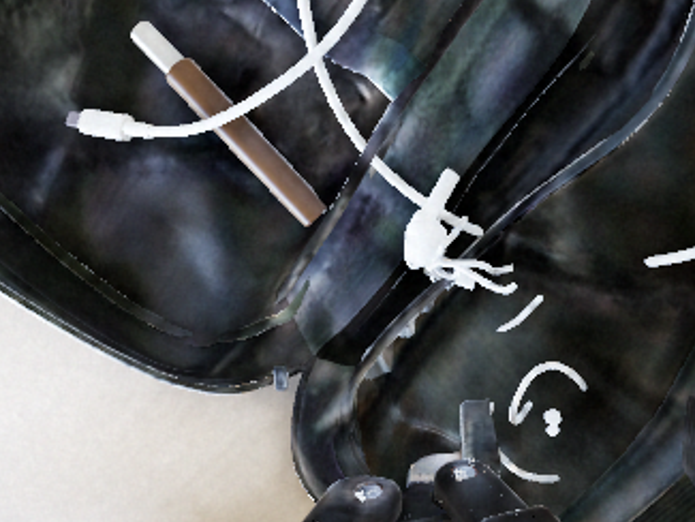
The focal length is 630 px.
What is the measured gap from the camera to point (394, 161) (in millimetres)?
198

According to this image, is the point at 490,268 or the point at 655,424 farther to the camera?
the point at 490,268

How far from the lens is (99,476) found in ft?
0.82

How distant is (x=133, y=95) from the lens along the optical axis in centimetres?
21.7

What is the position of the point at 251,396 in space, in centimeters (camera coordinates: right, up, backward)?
(-3.4, -5.2, -23.3)

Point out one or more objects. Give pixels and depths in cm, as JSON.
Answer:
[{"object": "white tangled strands", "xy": [435, 240], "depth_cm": 19.3}, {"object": "white charging cable", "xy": [118, 127], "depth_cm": 20.8}, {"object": "slim brown stick", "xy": [302, 204], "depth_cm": 20.3}]

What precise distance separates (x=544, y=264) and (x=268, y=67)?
10.3 centimetres

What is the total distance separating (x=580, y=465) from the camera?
7.06 inches

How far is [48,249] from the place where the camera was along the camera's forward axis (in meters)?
0.23

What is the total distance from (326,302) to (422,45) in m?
0.08

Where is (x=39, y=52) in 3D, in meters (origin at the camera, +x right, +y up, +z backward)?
(-0.094, 0.063, -0.221)

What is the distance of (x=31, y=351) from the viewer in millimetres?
246

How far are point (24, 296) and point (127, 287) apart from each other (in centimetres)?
3.0

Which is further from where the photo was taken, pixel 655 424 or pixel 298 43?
pixel 298 43

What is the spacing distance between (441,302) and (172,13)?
0.12 metres

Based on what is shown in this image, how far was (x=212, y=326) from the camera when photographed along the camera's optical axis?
0.719ft

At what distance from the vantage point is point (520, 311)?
0.19m
